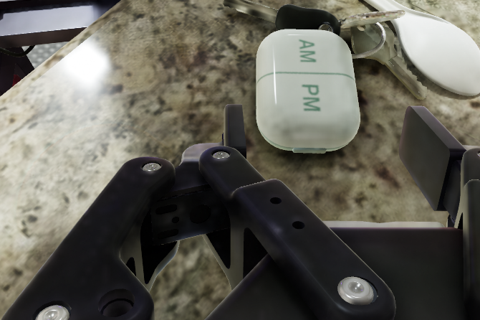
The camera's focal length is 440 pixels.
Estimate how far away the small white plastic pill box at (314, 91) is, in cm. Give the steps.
True size ≈ 4.3 cm
Edge pixels: (255, 91), (356, 91)
Size in pixels = 356 - 255 = 101 px
Distance = focal length · true size / size in pixels = 440 · 4.3 / 101 = 18.7 cm
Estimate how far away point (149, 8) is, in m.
0.23
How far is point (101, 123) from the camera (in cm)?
19.7
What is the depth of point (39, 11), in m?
0.54
